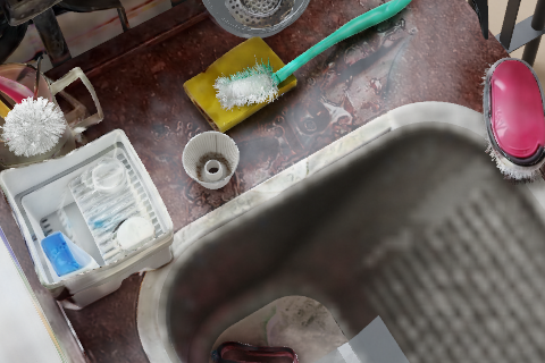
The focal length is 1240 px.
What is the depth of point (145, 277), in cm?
131.9
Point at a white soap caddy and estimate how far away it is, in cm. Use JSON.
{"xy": [55, 201], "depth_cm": 133.8}
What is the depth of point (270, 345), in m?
1.50
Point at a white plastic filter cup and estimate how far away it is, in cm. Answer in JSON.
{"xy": [220, 157], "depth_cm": 138.0}
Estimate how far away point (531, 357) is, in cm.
134.6
